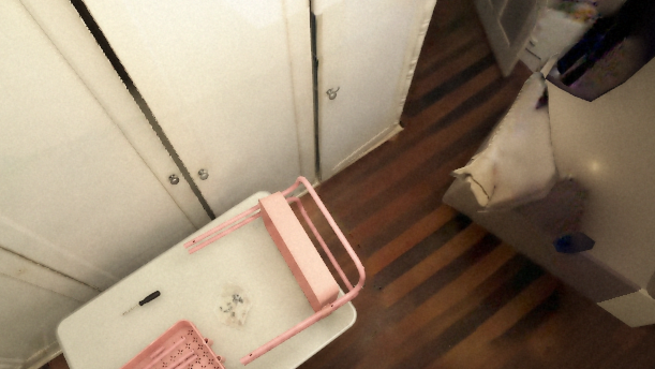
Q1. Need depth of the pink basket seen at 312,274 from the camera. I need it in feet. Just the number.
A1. 4.6

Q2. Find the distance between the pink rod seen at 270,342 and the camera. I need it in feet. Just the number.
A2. 4.6

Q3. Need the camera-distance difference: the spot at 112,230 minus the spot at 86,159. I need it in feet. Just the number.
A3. 1.2

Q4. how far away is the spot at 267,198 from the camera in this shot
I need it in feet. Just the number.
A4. 4.9

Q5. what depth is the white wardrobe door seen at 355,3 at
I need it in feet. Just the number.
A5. 4.6

